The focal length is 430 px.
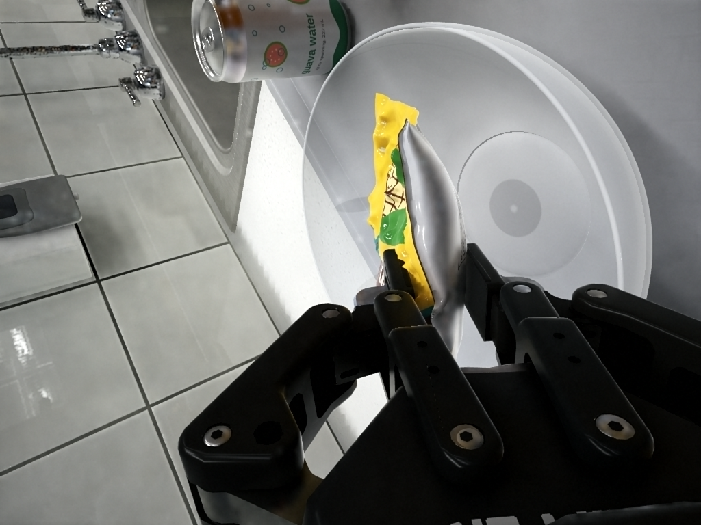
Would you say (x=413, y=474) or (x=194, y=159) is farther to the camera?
(x=194, y=159)

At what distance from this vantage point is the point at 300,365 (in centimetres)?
10.3

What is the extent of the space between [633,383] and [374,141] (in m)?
0.160

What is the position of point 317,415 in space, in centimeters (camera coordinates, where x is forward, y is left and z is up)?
(11.7, 0.9, -4.1)

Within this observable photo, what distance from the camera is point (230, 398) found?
0.093m

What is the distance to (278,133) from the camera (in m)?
0.479

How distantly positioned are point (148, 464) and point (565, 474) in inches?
22.50

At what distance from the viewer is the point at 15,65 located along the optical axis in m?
0.783

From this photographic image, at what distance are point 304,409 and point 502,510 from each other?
0.176ft

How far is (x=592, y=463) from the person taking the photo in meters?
0.073

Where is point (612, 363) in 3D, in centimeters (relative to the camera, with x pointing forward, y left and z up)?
(12.8, -7.7, -3.0)

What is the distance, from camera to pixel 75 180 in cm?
70.0

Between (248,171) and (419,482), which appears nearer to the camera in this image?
(419,482)

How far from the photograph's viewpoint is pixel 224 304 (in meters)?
0.666

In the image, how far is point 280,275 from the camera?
1.964ft

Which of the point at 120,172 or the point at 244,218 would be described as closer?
the point at 244,218

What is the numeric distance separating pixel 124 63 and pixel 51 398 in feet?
2.203
